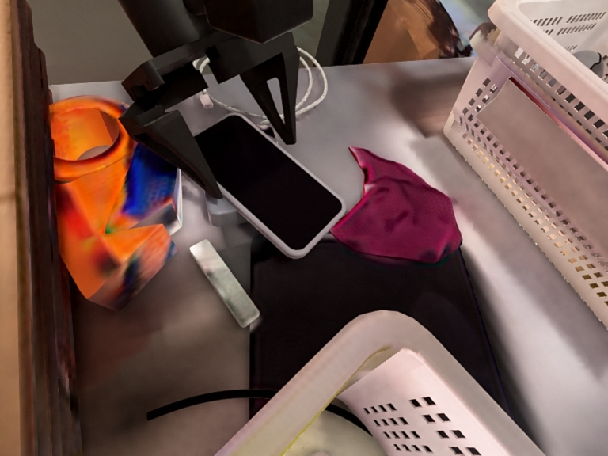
distance the pale rectangular bar @ (228, 282) to the phone @ (246, 153):
4.7 inches
range to point (590, 0):
13.3 inches
lens-to-pale rectangular bar @ (228, 282) distance:
9.6 inches
